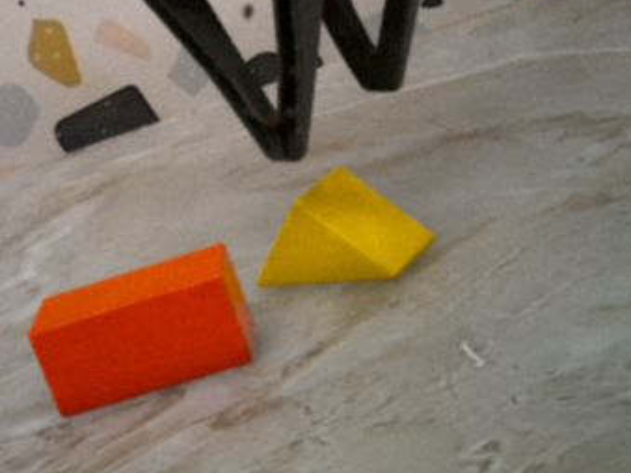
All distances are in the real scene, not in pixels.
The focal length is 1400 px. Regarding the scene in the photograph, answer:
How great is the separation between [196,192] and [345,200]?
0.160 meters

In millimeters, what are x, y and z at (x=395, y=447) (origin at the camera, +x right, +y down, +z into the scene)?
(18, 49, 329)

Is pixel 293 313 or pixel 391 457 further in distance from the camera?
pixel 293 313

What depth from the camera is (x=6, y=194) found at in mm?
702

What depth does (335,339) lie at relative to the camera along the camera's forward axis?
0.398m

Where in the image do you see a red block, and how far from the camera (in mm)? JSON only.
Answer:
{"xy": [170, 310], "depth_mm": 395}

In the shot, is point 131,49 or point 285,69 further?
point 131,49

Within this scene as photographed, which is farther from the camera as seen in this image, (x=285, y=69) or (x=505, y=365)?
(x=285, y=69)

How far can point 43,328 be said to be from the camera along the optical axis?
1.301ft

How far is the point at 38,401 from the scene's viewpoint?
0.426 m

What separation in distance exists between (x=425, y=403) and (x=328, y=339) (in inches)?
2.38

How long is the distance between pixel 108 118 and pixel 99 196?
5.84 inches

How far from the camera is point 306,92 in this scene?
0.391 m

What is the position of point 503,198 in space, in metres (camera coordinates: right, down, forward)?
(0.061, -0.013, 0.463)

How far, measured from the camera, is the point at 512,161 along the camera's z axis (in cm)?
49.5

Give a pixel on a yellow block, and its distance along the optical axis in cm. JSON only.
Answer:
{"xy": [328, 228], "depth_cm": 43.0}

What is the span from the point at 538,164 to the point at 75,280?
7.00 inches

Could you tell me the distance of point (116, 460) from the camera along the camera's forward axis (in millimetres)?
369

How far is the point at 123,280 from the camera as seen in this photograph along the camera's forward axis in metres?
0.413
